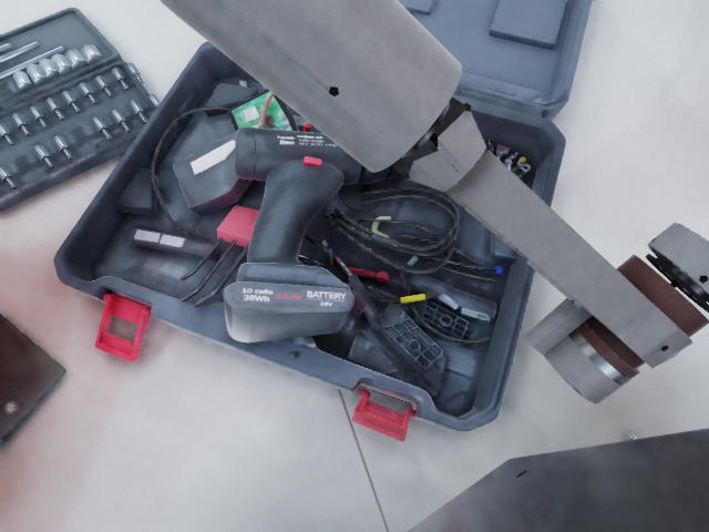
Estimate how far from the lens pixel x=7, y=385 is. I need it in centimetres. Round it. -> 43 centimeters
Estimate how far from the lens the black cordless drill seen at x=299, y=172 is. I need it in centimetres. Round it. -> 43 centimeters
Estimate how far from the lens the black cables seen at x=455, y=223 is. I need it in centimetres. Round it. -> 47 centimeters
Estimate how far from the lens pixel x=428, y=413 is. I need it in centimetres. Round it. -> 37 centimeters
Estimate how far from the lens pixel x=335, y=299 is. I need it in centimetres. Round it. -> 36 centimeters
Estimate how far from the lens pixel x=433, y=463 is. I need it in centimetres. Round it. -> 40 centimeters
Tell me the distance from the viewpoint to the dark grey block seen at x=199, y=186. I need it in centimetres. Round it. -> 48 centimeters
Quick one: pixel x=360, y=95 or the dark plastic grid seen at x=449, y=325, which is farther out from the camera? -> the dark plastic grid seen at x=449, y=325
